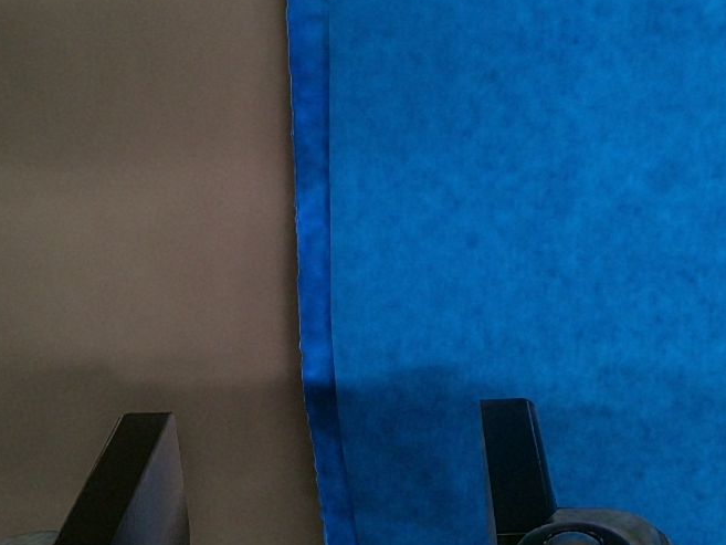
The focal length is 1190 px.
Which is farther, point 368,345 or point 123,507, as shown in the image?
point 368,345

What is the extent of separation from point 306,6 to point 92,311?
0.058 m

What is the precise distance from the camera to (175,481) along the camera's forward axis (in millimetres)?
159

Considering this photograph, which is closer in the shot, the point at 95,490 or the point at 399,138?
the point at 95,490

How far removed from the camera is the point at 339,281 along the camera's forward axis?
17.5 centimetres

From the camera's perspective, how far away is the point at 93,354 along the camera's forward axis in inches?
7.34

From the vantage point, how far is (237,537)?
195mm

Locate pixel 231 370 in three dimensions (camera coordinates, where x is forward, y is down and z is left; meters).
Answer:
(0.186, 0.015, 0.021)

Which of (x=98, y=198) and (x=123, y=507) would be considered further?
(x=98, y=198)

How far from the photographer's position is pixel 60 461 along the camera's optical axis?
0.630 feet

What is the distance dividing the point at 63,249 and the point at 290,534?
2.32 inches

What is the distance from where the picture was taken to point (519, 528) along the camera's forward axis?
125 mm

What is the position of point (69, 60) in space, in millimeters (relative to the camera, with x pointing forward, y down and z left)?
(173, -31, 43)

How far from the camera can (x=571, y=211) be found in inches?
6.84

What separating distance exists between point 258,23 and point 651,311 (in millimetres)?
72

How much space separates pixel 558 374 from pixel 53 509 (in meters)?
0.085

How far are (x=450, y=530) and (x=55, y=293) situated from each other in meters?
0.071

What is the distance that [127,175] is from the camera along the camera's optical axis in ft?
0.582

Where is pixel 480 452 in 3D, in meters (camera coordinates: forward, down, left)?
(0.185, 0.028, -0.018)

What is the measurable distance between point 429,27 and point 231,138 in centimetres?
3.4

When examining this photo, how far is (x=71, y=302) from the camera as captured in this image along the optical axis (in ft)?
0.603
